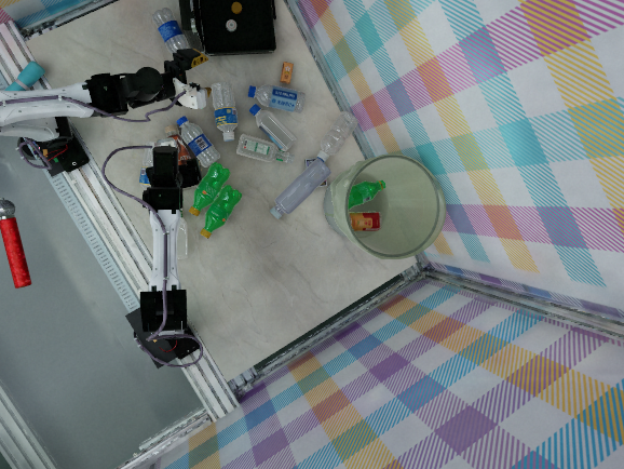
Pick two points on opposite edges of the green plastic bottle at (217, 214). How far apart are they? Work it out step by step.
Physical size ≈ 14.5 cm
Opposite edges: (206, 232), (234, 189)
Apparent size = √((234 − 206)² + (232 − 189)²) = 51 px
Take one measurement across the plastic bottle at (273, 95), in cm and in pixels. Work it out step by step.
Physical size ≈ 14.9 cm
Opposite edges: (253, 91), (304, 103)
Apparent size = √((304 − 253)² + (103 − 91)²) = 52 px
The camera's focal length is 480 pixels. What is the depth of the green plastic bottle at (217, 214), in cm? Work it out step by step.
Distance = focal length × physical size ÷ apparent size = 480 × 14.5 ÷ 51 = 136.5 cm
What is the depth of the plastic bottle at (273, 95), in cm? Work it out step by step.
Distance = focal length × physical size ÷ apparent size = 480 × 14.9 ÷ 52 = 137.5 cm
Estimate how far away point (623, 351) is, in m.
0.846
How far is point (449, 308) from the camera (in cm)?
133.6
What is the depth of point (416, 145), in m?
1.250
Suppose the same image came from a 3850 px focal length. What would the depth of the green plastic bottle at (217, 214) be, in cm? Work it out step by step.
Distance = focal length × physical size ÷ apparent size = 3850 × 14.5 ÷ 51 = 1094.6 cm
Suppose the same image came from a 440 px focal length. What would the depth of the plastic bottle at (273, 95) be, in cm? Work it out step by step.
Distance = focal length × physical size ÷ apparent size = 440 × 14.9 ÷ 52 = 126.1 cm
